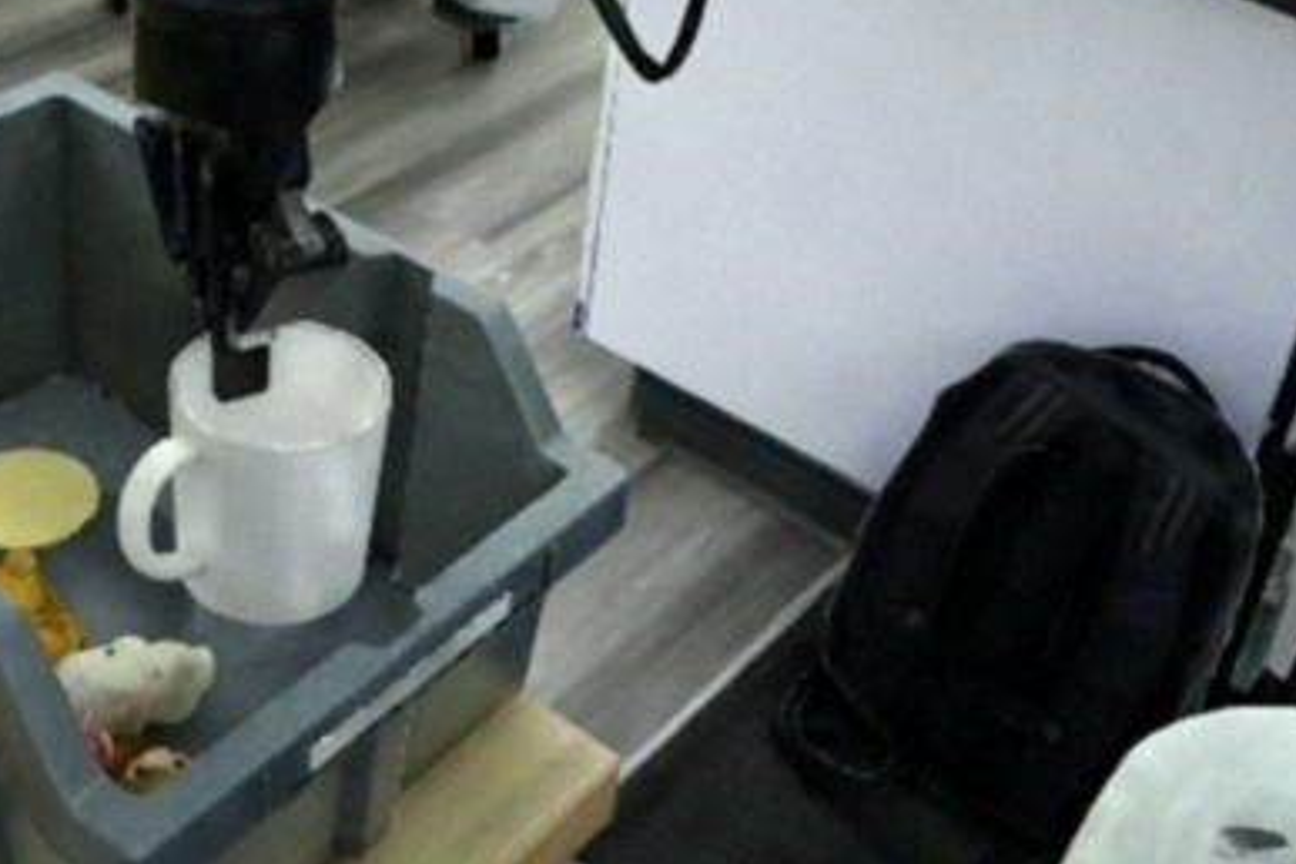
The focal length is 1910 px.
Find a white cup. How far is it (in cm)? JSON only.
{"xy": [272, 493], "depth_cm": 67.5}
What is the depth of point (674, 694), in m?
2.04
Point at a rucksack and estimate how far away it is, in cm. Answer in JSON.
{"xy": [1080, 534], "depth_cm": 177.4}
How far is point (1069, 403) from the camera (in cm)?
179.7
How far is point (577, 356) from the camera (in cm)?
254.9
